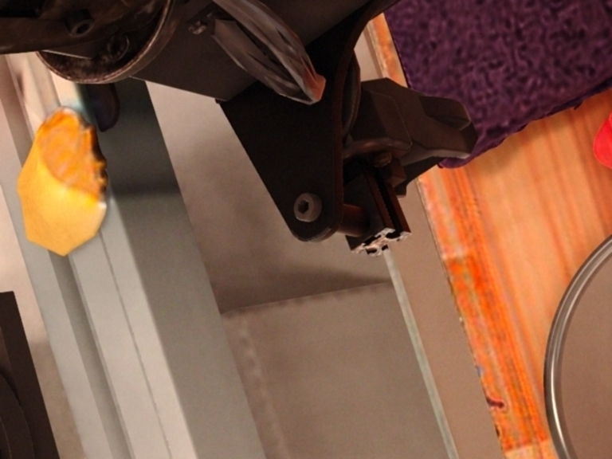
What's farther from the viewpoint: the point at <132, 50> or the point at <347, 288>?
point at <347, 288>
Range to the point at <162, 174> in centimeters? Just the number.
72.6
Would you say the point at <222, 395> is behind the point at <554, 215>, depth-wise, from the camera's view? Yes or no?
Yes
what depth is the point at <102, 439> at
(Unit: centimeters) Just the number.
70.6
